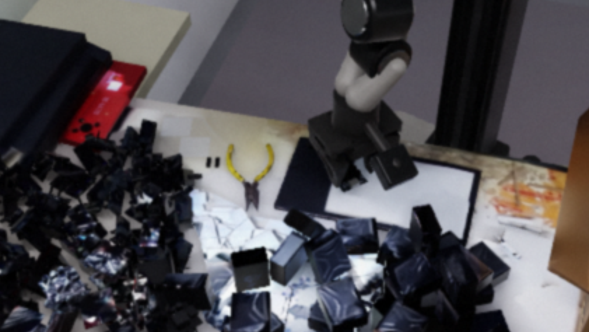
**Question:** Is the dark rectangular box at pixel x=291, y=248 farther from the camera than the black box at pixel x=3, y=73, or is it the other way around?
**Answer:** The black box

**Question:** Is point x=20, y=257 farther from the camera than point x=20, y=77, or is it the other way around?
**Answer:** Point x=20, y=77

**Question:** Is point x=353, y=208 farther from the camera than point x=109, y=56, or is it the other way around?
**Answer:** Point x=109, y=56

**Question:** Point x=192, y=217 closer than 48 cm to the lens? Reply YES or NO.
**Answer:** NO

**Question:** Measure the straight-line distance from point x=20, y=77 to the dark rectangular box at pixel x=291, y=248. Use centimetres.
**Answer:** ~47.8 cm

